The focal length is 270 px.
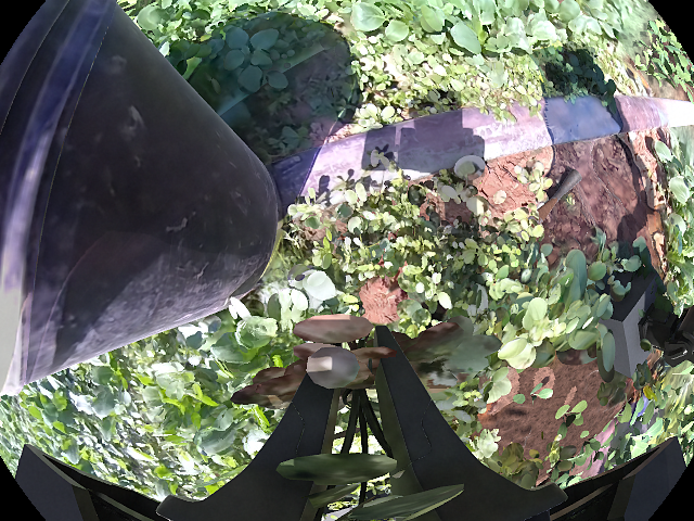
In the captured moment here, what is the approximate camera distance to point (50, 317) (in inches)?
2.97

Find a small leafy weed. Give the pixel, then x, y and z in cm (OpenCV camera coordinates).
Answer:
(328,472), at (-0.4, 4.1, 4.2)

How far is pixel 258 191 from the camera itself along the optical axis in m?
0.30

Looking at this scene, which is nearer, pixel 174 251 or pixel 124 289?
pixel 124 289

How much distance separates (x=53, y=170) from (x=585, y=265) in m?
0.56

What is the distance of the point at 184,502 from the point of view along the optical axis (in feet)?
0.10

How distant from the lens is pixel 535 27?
289 millimetres

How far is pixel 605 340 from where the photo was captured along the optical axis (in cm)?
25.3

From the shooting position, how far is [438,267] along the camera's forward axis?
1.014 feet

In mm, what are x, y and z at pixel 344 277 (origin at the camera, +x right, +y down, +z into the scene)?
(-3, 20, 319)

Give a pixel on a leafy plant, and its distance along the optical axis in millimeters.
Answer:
(512,36), 290 millimeters

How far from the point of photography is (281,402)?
97mm

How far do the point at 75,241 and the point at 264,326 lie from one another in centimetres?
25.6

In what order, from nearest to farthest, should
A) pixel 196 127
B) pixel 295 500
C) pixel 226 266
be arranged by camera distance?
pixel 295 500, pixel 196 127, pixel 226 266

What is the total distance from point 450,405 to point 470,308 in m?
0.12

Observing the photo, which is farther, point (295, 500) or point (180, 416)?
point (180, 416)

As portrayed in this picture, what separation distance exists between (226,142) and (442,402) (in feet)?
1.21

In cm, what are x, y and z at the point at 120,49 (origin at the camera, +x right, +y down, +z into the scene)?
(-12.1, -11.3, 7.9)

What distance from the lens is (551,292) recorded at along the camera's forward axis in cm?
27.1
